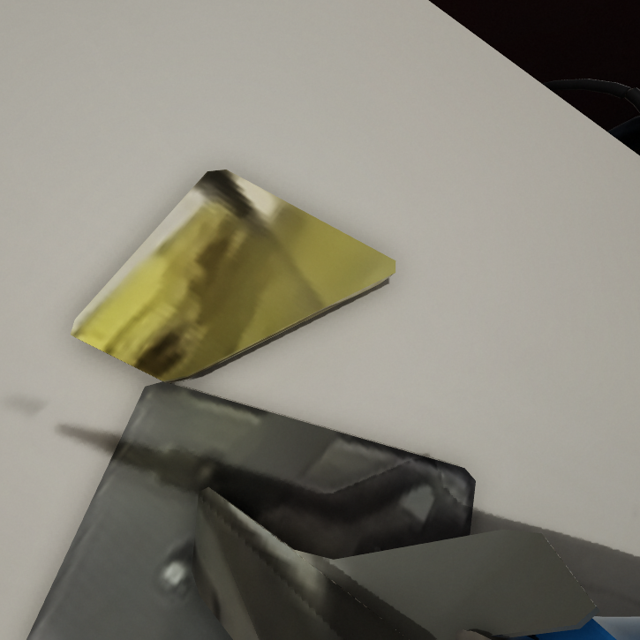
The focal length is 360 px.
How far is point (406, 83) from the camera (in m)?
0.120
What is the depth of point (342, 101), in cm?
11.3
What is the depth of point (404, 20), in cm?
12.9
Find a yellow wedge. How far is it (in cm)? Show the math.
Position in the image: (176, 303)
Edges: (159, 379), (308, 213)
Size in pixels = √((308 - 159)² + (379 - 213)²) = 223 px
Real size ≈ 5.1 cm
Distance from the camera = focal length · real size / size in pixels = 360 · 5.1 / 223 = 8.2 cm
